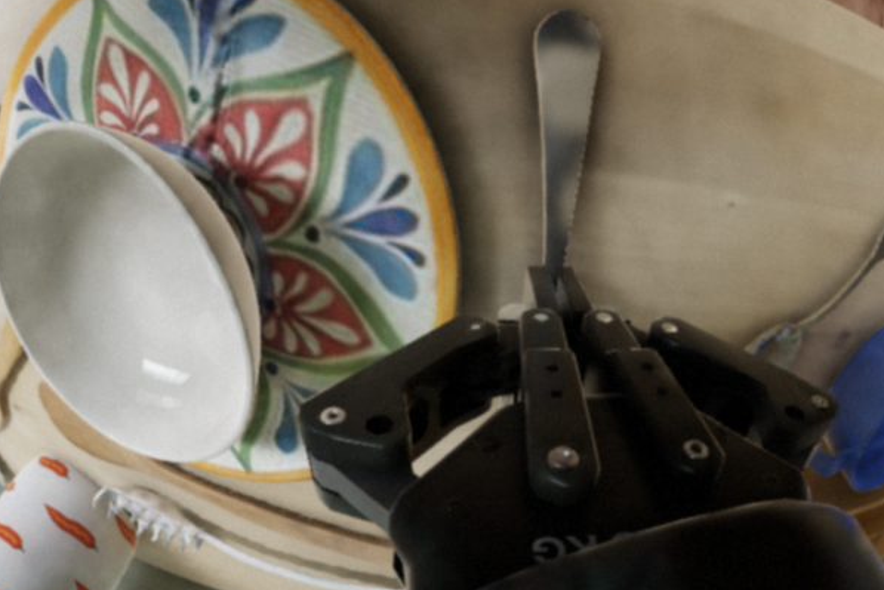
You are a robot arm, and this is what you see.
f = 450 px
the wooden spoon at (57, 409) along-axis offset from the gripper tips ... 1.1 cm.
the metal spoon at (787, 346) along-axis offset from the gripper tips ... 0.6 cm.
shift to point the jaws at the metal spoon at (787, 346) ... 13.2 cm to the right; 3.8 cm down.
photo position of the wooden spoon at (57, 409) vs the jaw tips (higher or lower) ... Lower.
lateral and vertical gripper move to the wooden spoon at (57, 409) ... 33.7 cm to the left; 11.9 cm down.
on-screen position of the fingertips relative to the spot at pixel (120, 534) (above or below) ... Above.
